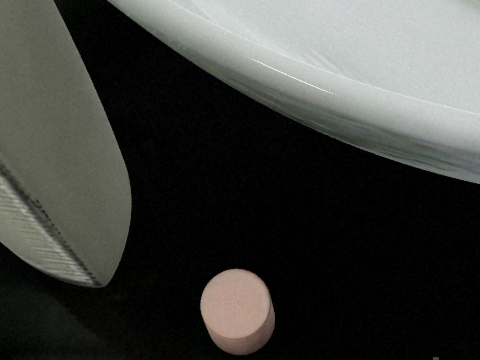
Can I get the width of the pink cap?
Answer: 2.3 cm wide.
What depth does the camera see the pink cap at?
Answer: The camera is 20.8 cm from the pink cap.
